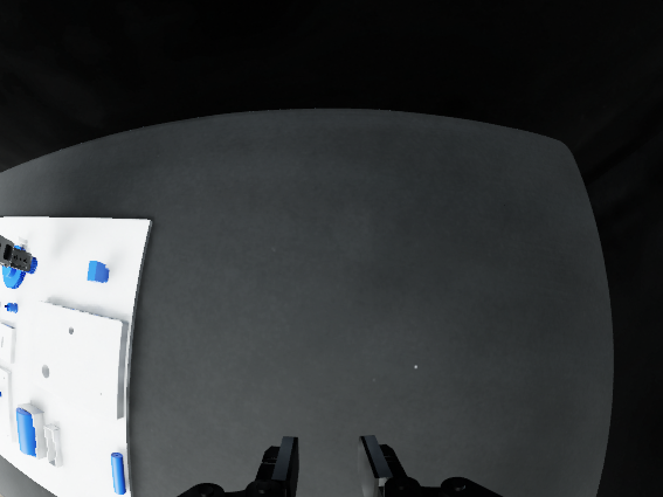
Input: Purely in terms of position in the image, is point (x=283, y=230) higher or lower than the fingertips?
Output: Point (x=283, y=230) is higher in the image.
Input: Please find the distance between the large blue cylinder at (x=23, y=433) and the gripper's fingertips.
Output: 39.0cm from the fingertips.
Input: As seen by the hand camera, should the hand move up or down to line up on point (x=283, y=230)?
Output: Needs to go up.
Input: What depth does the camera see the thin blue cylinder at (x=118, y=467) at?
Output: That's 21.4cm.
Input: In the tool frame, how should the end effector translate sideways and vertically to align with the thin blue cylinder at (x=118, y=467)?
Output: Go 21.3cm left and 11.9cm down.
